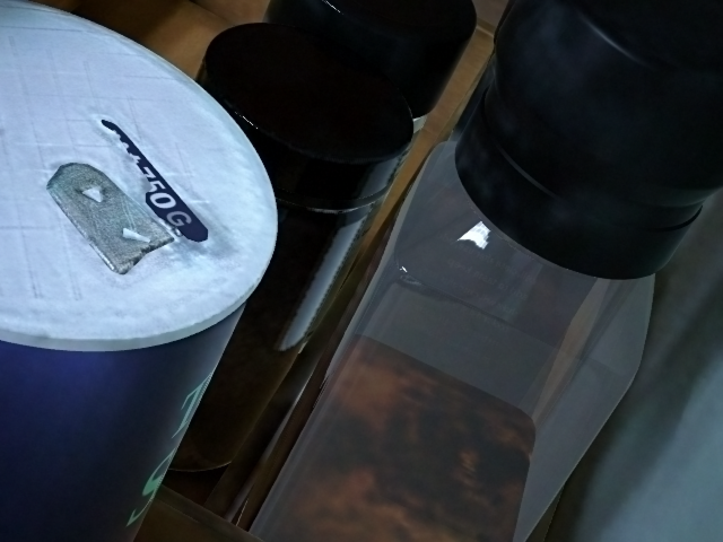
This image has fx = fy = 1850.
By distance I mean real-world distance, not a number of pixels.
Now find how far pixel x=627, y=208 is from pixel x=501, y=106.
Answer: 3.0 cm
How far is pixel x=0, y=367 from where the picture was taken?
Answer: 26.7 cm
Pixel x=244, y=350 is how far from the camera?
Answer: 42.8 cm
